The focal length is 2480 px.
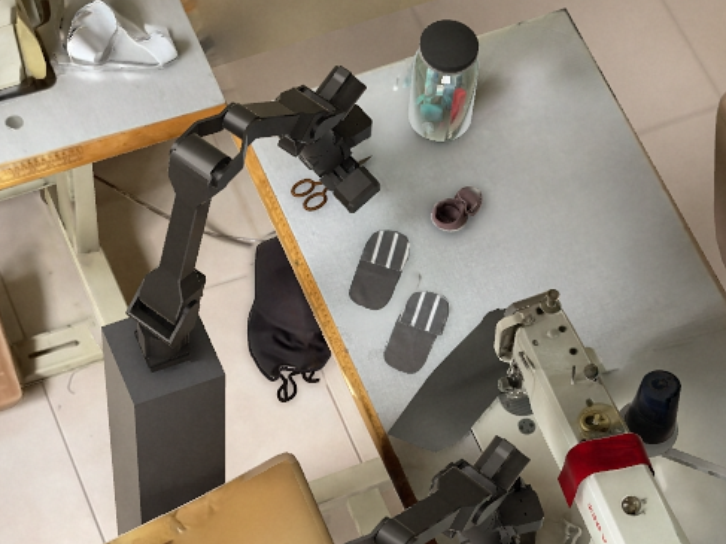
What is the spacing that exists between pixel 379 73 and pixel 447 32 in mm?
223

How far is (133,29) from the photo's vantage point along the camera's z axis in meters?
3.870

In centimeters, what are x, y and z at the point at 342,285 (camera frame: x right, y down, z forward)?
(-3.1, 2.0, 366.2)

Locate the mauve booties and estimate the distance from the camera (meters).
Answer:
(449,207), 3.737 meters

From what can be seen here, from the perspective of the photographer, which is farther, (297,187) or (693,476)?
(297,187)

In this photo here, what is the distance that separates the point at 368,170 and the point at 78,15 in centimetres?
51.8

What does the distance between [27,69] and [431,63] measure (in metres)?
0.639

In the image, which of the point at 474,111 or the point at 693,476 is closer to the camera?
the point at 693,476

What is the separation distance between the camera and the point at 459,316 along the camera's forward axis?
3643mm

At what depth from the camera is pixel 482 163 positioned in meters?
3.790

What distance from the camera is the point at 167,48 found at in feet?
12.603

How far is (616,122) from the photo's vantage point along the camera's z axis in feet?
12.607

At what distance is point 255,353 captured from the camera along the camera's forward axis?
14.718 feet

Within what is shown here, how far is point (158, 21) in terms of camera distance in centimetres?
388.0

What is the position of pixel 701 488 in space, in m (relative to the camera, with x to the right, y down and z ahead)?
(0.480, 0.306, 3.513)

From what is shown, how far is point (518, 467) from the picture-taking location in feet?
10.581

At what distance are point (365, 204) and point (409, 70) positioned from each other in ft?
0.861

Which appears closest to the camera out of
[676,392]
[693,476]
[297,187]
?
[676,392]

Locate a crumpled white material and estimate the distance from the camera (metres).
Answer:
[103,32], 3.830 metres
